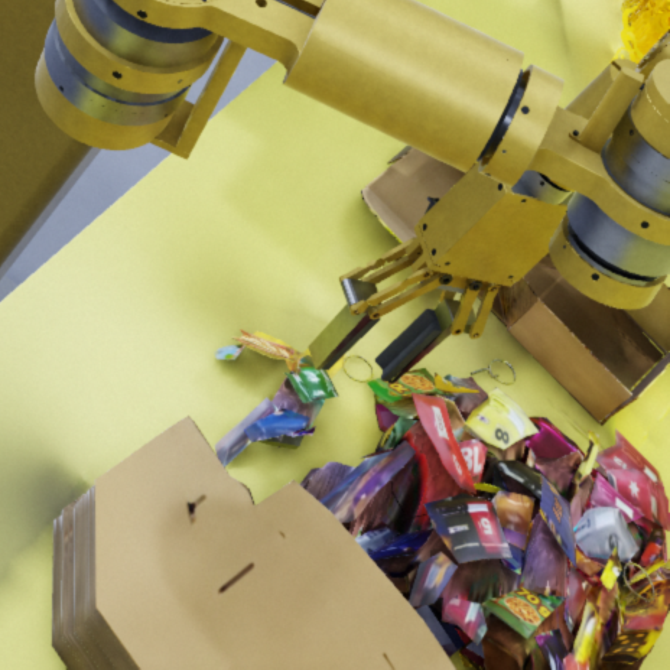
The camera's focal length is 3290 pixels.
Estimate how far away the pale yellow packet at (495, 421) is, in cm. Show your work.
True span ~ 4.1 cm
Edge pixels: (478, 404), (515, 441)
Span in pixels = sqrt((515 - 478)**2 + (441 - 404)**2) = 52 px
Distance from the camera = focal length * true span / span in pixels = 3290 * 4.1 / 52 = 259.4 cm
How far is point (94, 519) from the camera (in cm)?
229.0
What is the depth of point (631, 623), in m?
2.48
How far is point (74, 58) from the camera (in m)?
2.05
